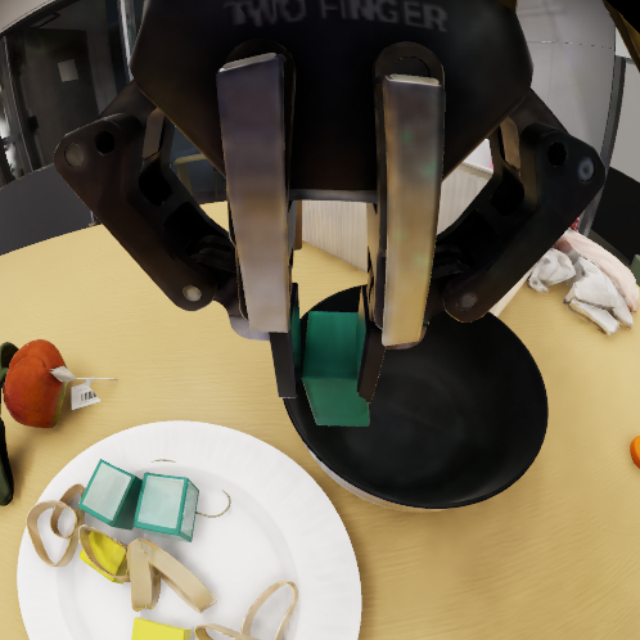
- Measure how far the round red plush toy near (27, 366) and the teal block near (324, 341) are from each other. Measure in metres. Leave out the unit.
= 0.237
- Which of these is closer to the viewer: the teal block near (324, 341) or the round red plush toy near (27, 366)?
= teal block
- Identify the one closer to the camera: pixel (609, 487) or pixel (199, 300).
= pixel (199, 300)
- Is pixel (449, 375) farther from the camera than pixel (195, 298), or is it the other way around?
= pixel (449, 375)
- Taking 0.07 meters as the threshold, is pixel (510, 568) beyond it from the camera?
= yes
